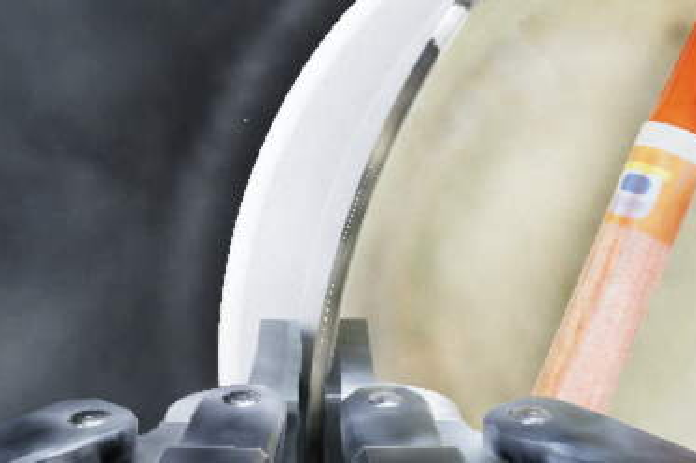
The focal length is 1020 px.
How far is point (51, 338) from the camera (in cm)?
19.4
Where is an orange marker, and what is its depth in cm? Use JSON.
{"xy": [665, 198], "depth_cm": 22.1}
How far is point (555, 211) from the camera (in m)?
0.237
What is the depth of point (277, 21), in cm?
20.9
